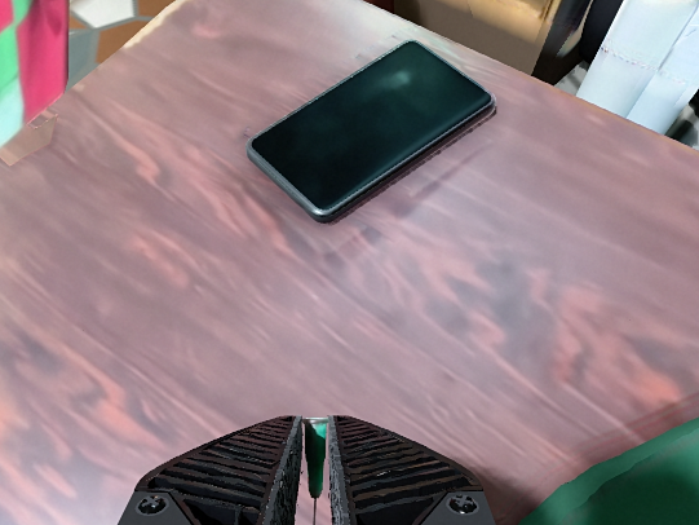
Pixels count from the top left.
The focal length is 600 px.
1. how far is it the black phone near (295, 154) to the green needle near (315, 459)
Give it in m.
about 0.244 meters
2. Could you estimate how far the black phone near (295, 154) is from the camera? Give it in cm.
about 36.5 centimeters
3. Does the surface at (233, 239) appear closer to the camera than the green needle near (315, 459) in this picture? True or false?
false
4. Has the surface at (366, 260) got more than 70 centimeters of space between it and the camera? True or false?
false
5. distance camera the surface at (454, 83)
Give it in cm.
about 40.1 centimeters
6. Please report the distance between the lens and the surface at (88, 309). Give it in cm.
about 31.9 centimeters
